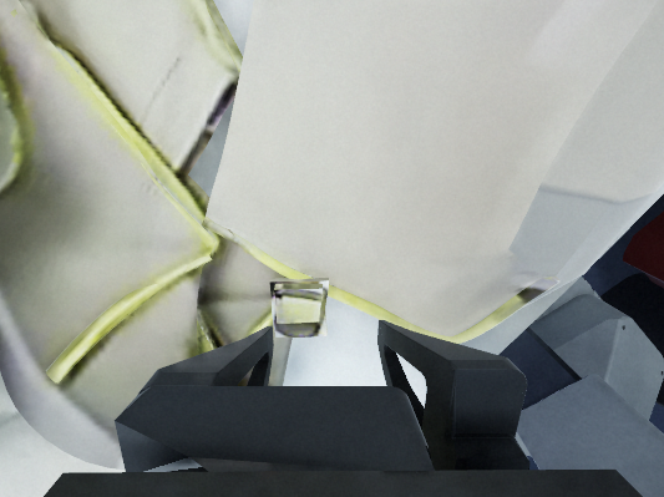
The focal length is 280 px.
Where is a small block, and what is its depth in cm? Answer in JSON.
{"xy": [298, 303], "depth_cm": 20.8}
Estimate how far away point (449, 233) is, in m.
0.16
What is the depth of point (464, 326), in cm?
21.2
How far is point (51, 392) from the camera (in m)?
0.13
